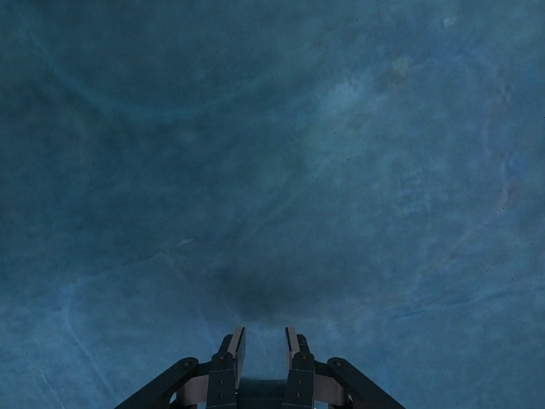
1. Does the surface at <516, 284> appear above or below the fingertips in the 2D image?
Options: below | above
above
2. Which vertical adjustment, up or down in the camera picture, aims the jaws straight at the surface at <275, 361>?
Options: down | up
down
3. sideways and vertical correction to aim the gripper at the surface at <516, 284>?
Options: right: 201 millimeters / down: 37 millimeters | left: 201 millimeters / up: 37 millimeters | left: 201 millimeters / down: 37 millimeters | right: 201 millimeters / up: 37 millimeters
right: 201 millimeters / up: 37 millimeters
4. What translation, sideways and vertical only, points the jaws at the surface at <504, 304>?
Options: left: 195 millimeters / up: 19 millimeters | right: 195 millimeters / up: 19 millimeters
right: 195 millimeters / up: 19 millimeters
